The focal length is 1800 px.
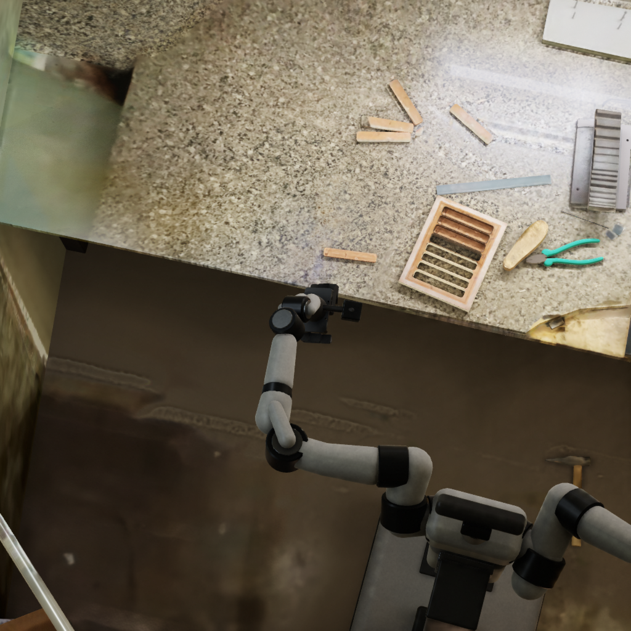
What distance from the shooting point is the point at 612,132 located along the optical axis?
13.847 feet

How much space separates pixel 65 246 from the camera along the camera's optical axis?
5238mm

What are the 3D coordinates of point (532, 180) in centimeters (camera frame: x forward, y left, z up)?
(426.9, -51.6, 32.0)

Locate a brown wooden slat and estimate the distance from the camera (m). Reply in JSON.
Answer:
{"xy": [369, 259], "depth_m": 4.228}

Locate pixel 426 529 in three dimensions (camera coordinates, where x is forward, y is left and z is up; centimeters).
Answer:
(372.7, -22.9, -44.4)

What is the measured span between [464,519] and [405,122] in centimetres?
114.4

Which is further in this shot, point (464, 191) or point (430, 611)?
point (464, 191)

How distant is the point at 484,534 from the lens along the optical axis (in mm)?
3568

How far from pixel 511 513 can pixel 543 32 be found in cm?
132.9

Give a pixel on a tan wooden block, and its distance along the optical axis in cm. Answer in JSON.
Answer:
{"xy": [533, 233], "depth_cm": 421.3}

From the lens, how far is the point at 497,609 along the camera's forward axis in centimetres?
477.5

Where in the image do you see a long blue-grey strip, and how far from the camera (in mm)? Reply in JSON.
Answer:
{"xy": [519, 182], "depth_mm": 4269}

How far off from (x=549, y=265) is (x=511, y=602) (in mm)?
1050

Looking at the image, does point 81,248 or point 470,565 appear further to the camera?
point 81,248

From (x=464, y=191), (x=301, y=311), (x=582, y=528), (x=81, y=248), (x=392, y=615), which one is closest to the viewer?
(x=582, y=528)

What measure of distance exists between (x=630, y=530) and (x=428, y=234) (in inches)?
38.03

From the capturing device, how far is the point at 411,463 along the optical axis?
367.9 centimetres

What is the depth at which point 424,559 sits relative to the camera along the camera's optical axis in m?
4.808

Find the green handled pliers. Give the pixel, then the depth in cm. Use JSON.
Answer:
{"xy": [546, 260], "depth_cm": 420.7}

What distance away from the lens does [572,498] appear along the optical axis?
366.2cm

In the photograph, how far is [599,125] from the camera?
4226mm
